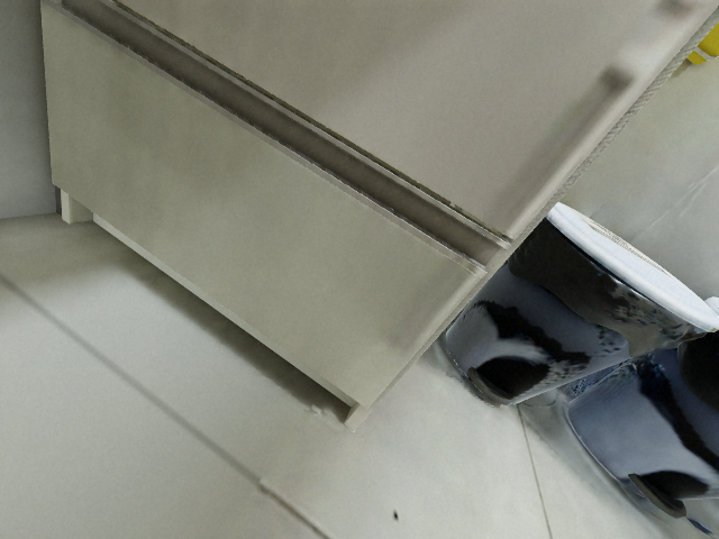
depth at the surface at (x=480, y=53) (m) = 0.18
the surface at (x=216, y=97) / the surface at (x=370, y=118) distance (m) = 0.17
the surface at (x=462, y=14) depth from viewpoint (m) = 0.18
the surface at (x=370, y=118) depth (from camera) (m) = 0.21
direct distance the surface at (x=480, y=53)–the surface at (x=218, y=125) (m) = 0.23
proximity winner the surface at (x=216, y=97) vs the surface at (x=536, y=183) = surface at (x=536, y=183)
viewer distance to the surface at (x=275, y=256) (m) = 0.29
